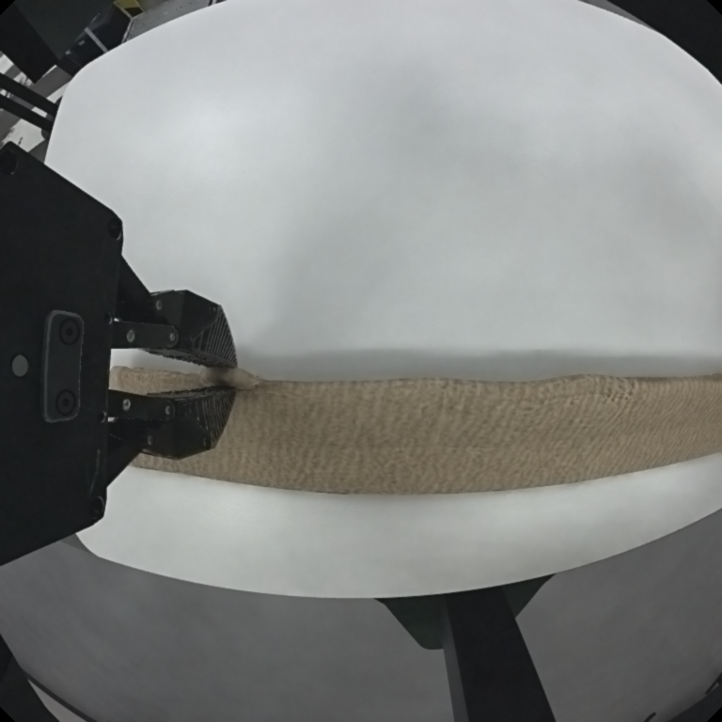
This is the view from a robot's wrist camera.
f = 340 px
How do the spot at pixel (95, 317) and the spot at pixel (382, 36) compare, which is closer to the camera? -> The spot at pixel (95, 317)
How do the spot at pixel (516, 686) and the spot at pixel (202, 459) compare, which is closer to the camera? -> The spot at pixel (202, 459)
How do the spot at pixel (607, 543) and the spot at pixel (172, 628) compare, which is closer to the camera? -> The spot at pixel (607, 543)
Need depth of the spot at pixel (341, 213) from the camera. -> 220 mm
Distance from the spot at pixel (516, 686) to the spot at pixel (202, 459)? -> 671 mm
